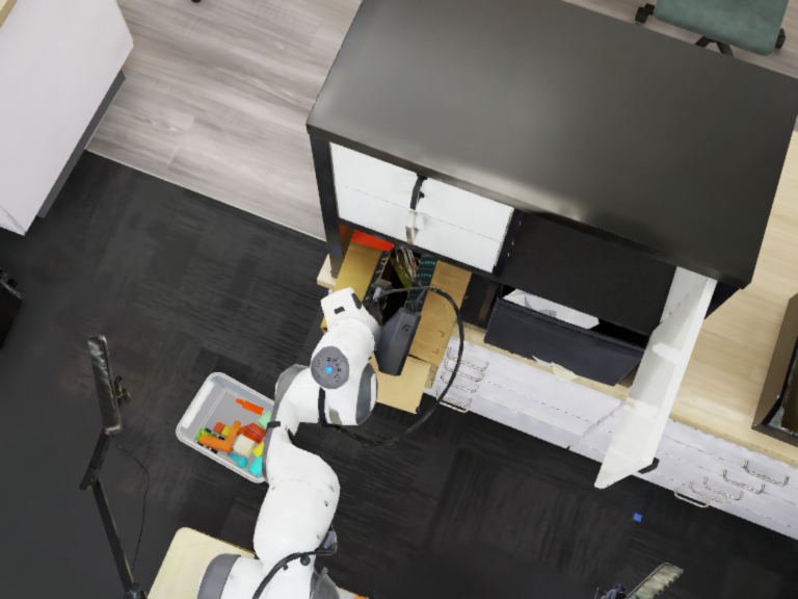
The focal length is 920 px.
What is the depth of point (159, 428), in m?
2.998
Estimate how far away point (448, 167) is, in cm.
151.3
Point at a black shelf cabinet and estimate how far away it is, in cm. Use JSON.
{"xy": [415, 115], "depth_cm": 154.3}
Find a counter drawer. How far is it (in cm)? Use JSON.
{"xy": [757, 519], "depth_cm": 276.0}
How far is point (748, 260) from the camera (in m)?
1.469
